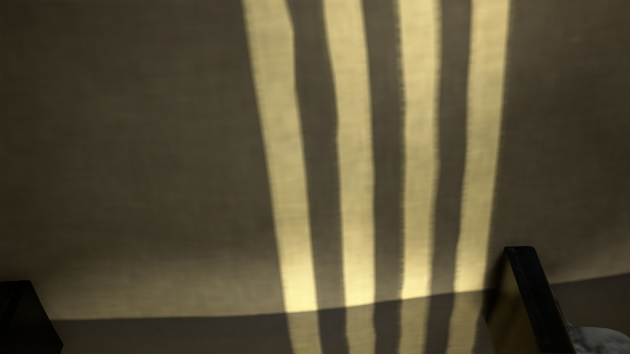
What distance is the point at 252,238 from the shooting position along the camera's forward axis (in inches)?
4.78

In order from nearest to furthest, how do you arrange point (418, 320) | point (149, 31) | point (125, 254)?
point (149, 31) → point (125, 254) → point (418, 320)

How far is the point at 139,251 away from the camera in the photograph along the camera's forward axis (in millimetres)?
121

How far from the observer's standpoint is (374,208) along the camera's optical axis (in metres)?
0.122

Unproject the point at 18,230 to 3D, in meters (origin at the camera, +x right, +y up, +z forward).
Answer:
(-0.049, -0.009, 0.117)

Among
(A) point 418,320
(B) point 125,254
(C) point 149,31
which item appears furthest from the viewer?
(A) point 418,320

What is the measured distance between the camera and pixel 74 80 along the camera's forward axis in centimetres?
10.0

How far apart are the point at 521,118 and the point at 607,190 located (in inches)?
0.99

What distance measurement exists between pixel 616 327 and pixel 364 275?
64 millimetres

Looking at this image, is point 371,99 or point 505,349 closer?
point 371,99

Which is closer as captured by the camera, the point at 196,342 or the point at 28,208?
the point at 28,208

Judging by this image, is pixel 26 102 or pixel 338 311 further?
pixel 338 311

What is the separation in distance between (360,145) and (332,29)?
0.069ft

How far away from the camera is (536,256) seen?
131mm

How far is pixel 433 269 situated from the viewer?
13.4 centimetres

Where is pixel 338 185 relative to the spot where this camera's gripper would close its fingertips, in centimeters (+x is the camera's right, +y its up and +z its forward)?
(1.1, 0.7, -4.0)

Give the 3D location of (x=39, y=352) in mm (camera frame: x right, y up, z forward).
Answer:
(-50, -32, 129)

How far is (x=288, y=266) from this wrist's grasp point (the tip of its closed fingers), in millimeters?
32

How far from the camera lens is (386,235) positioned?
12.6 centimetres

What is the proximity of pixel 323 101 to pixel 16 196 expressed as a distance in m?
0.051

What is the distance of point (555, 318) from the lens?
0.118 metres

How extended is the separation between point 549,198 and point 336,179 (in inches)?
1.59

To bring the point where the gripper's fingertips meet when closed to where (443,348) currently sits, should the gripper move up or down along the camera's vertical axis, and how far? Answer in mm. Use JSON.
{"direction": "down", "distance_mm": 29}

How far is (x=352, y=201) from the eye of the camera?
0.120m

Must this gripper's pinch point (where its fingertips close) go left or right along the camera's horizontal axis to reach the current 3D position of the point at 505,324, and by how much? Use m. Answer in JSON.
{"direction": "right", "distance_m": 0.043}

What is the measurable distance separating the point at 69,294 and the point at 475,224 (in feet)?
0.247

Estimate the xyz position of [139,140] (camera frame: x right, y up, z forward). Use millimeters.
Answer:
(-26, 6, 107)
